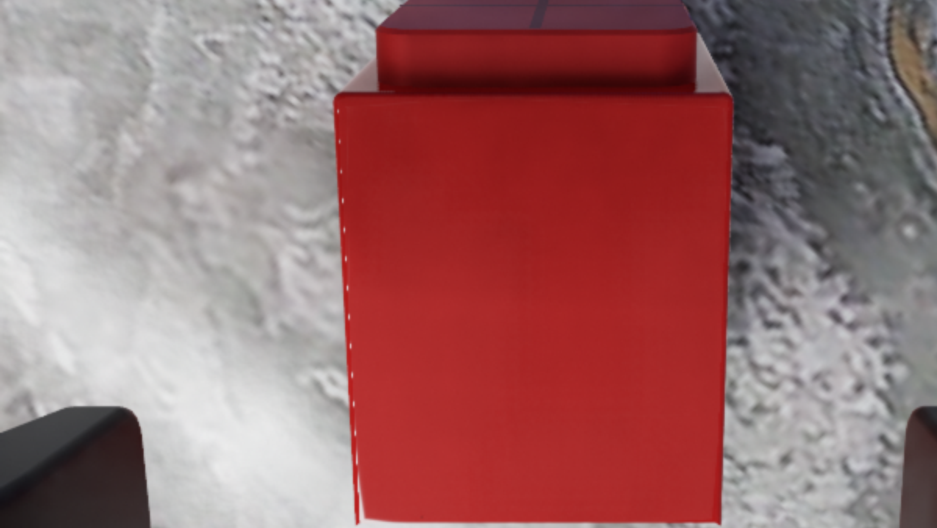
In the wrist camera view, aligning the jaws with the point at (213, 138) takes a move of 4 cm to the left and 1 cm up.
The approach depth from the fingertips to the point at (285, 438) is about 6 cm.
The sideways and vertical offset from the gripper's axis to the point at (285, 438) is 3 cm to the left and 3 cm down.
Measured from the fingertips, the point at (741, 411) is 6 cm away.
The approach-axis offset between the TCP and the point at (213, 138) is 6 cm.
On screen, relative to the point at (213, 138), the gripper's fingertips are lower.
